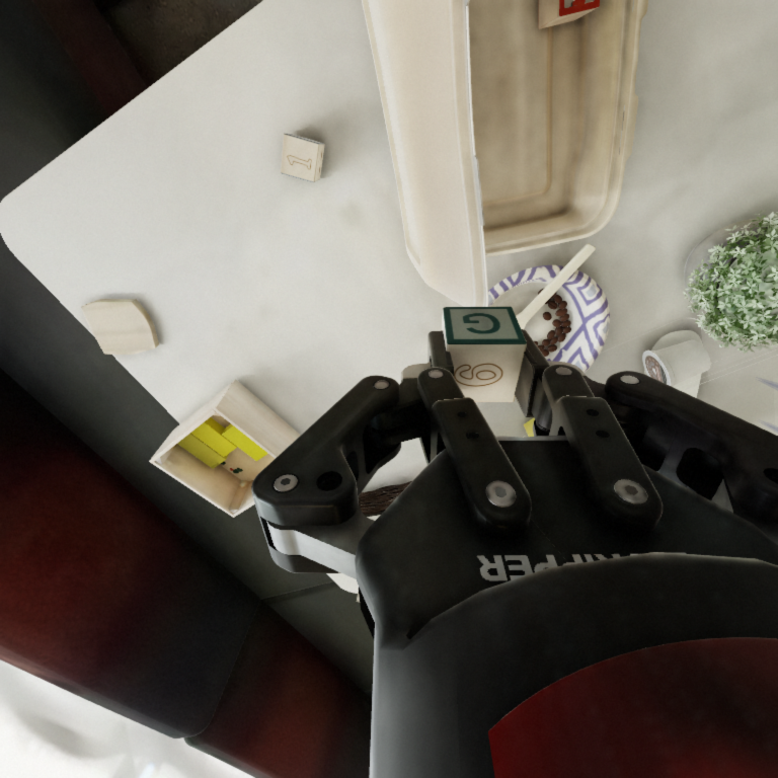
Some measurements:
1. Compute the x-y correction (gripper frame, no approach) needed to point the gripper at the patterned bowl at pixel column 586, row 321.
To line the gripper up with the patterned bowl at pixel column 586, row 321 in its own frame, it should move 16.9 centimetres right and 7.6 centimetres down.
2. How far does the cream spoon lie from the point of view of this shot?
The cream spoon appears at a camera distance of 35.6 centimetres.
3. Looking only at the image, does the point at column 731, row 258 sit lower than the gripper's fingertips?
No.
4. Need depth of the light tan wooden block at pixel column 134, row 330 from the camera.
Looking through the camera, the light tan wooden block at pixel column 134, row 330 is about 43.5 centimetres away.
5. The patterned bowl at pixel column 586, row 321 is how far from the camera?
The patterned bowl at pixel column 586, row 321 sits 40.9 centimetres from the camera.
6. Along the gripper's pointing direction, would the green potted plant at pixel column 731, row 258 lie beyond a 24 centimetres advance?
No.
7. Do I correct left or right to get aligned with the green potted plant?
For alignment with the green potted plant, the direction of travel is right.
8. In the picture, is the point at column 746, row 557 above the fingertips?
No.
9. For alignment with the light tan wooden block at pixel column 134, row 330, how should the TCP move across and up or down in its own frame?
To center the light tan wooden block at pixel column 134, row 330 on the tool axis, the gripper moves 33.3 centimetres left and 9.5 centimetres down.
